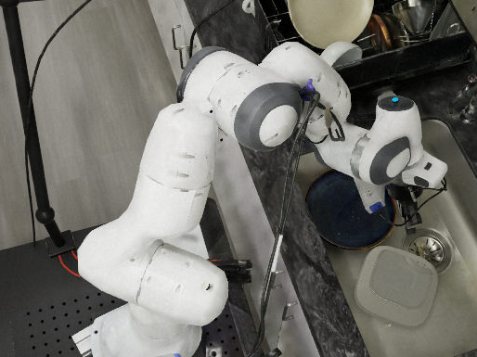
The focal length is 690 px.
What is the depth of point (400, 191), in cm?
143.0
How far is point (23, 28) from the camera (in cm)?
282.8
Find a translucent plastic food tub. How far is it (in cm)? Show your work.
Location: (379, 291)
Opposite edges: (359, 274), (434, 299)
Span in the image = √((434 − 359)² + (299 − 274)²) = 79 px
Real span ≈ 17.5 cm
Distance from the camera = focal length × real span / span in the image = 690 × 17.5 / 79 = 152.8 cm
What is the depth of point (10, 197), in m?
2.451
